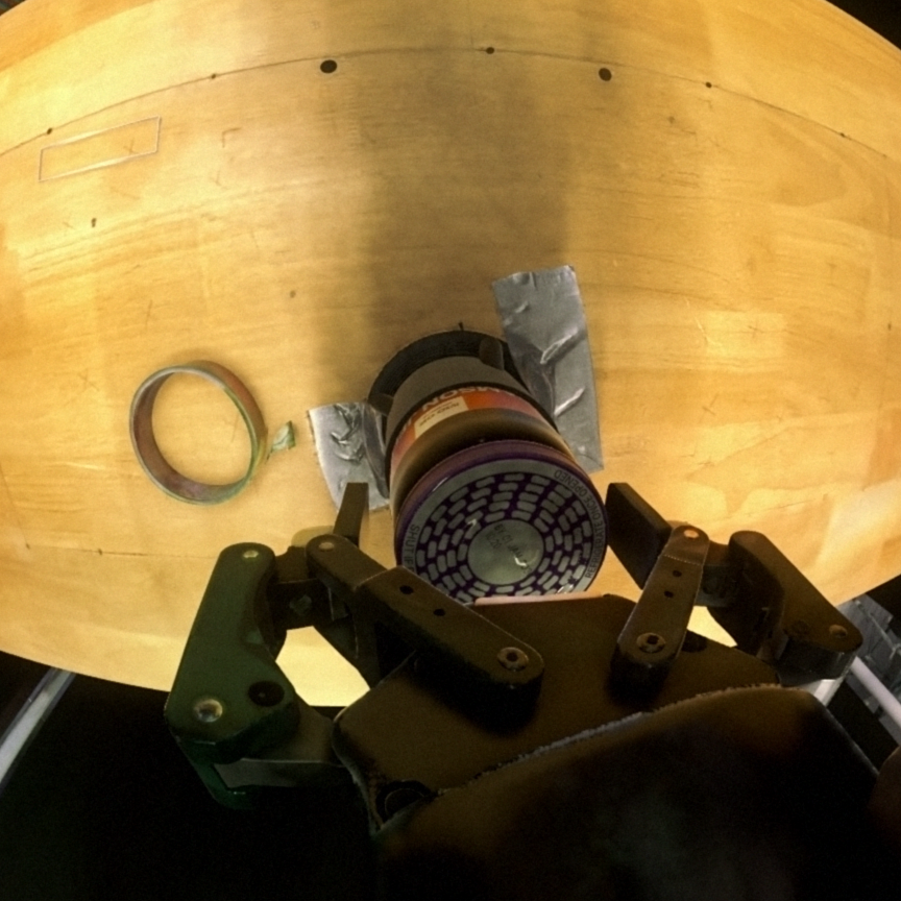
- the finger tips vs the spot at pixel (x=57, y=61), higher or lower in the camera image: lower
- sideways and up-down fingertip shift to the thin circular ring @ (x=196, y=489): 0.157 meters to the left, 0.039 meters down
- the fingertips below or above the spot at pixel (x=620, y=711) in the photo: above
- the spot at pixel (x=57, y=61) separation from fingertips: 0.390 meters
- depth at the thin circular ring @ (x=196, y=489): 0.258 meters
